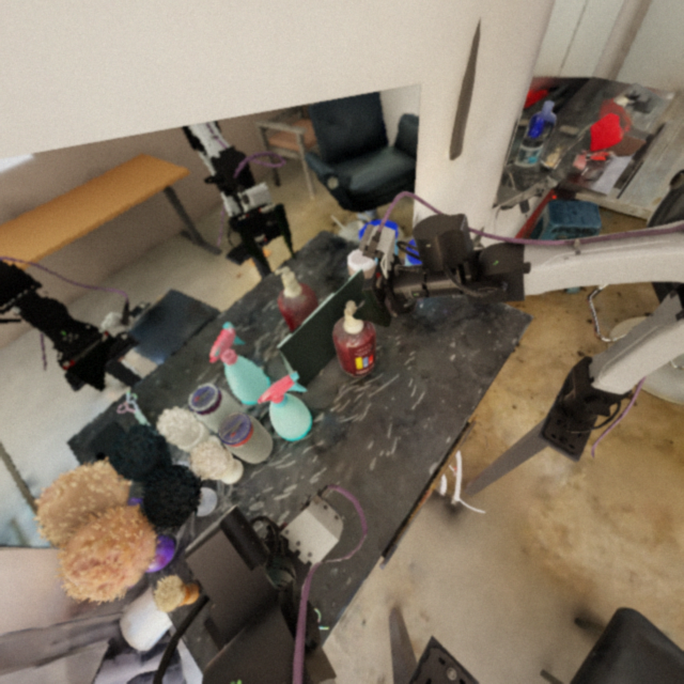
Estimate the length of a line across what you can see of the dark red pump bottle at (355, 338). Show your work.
Physical size ≈ 9.7 cm
Edge pixels: (332, 338), (375, 338)
Size in the image = 375 - 332 = 43 px
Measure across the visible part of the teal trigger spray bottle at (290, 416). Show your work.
Physical size ≈ 7.9 cm
Edge pixels: (274, 427), (306, 407)
Size in the image = √((306 - 274)² + (427 - 407)²) = 38 px
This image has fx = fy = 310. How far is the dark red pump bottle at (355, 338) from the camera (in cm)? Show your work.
Depth = focal length · physical size / size in the image = 310 · 9.7 / 43 = 69.9 cm
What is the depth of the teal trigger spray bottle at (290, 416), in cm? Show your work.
Depth = focal length · physical size / size in the image = 310 · 7.9 / 38 = 64.4 cm
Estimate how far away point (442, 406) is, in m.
0.727
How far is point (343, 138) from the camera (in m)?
0.539
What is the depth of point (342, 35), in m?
0.444
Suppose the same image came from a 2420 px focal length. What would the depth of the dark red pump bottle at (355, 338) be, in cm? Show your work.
Depth = focal length · physical size / size in the image = 2420 · 9.7 / 43 = 545.9 cm
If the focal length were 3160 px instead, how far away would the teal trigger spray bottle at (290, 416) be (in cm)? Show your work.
Depth = focal length · physical size / size in the image = 3160 · 7.9 / 38 = 656.9 cm
